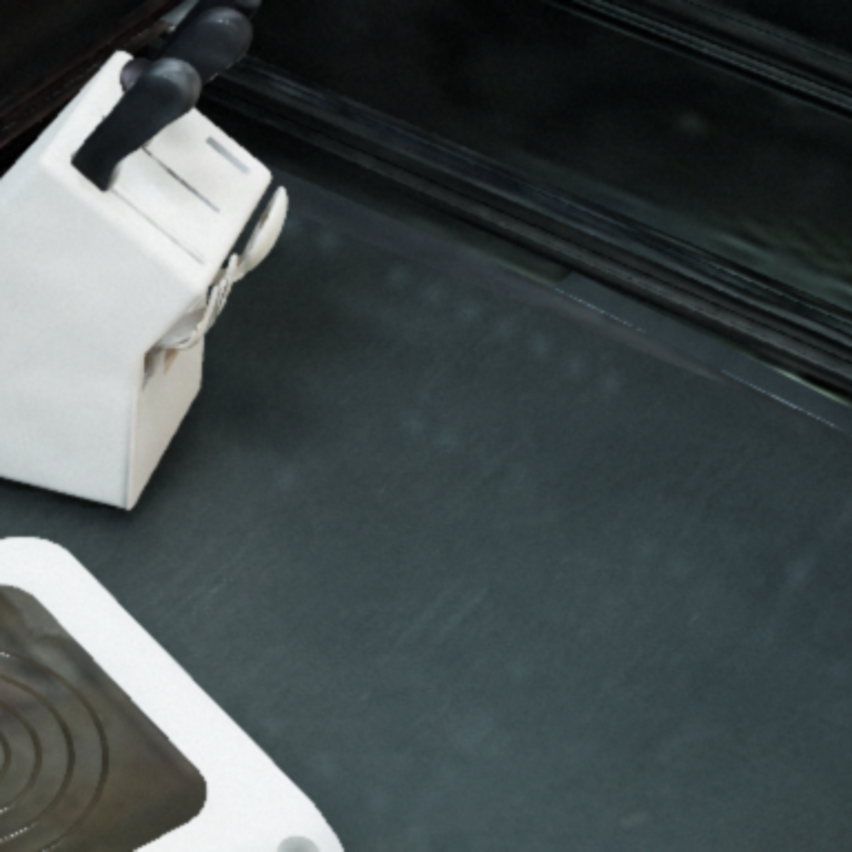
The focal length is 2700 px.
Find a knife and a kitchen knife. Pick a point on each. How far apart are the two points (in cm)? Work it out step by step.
Knife: pixel (149, 116), depth ≈ 79.9 cm
Kitchen knife: pixel (200, 47), depth ≈ 82.2 cm
Difference across the image ≈ 2.8 cm
Depth difference = 82.2 - 79.9 = 2.3 cm
Straight-line distance = √(difference across the image² + depth difference²) = √(2.8² + 2.3²) = 3.6 cm
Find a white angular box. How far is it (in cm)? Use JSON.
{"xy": [25, 380], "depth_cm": 87.2}
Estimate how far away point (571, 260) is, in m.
1.027
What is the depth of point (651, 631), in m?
0.878
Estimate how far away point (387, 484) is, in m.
0.924
